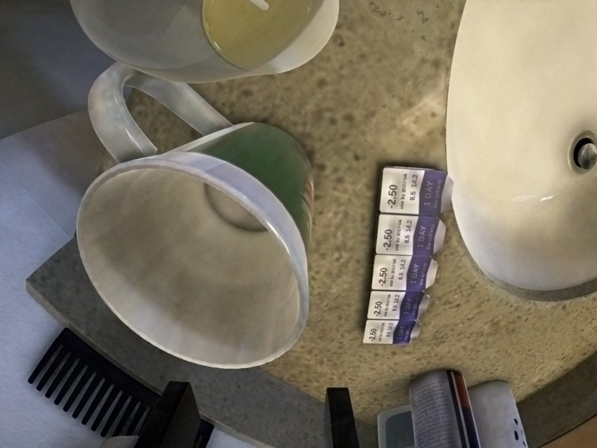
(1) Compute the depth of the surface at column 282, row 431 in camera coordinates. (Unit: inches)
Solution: 10.0 inches
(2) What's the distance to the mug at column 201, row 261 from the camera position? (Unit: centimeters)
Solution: 16.6 centimeters
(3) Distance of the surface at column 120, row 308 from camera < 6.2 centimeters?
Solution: no
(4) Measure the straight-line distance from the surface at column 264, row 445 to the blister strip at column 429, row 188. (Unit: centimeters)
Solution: 26.4 centimeters
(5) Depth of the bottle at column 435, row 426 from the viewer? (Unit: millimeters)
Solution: 212 millimeters
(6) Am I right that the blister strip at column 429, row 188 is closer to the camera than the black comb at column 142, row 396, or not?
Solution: yes
